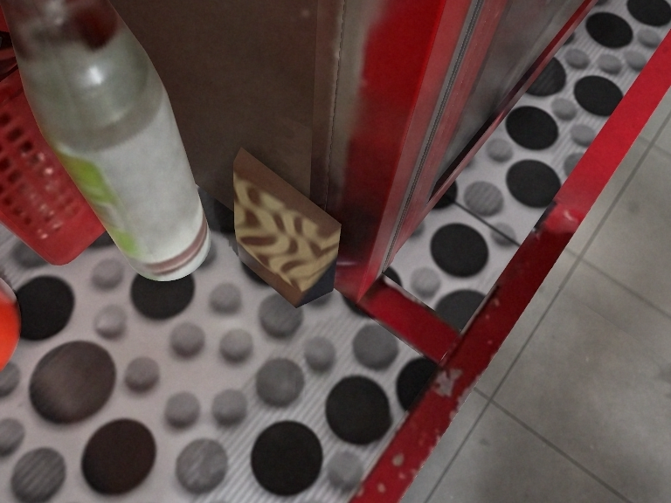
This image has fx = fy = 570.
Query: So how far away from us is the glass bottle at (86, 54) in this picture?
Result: 18.2 cm.
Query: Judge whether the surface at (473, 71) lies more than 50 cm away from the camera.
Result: No.
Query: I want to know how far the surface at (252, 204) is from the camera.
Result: 28.0 cm.
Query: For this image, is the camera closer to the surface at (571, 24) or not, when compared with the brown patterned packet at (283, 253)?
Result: No.
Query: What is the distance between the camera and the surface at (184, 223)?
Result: 28.8 cm.
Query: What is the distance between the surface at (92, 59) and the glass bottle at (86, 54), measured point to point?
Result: 0.3 cm.
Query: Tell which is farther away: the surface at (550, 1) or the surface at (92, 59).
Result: The surface at (550, 1).
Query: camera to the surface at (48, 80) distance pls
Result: 18.7 cm.
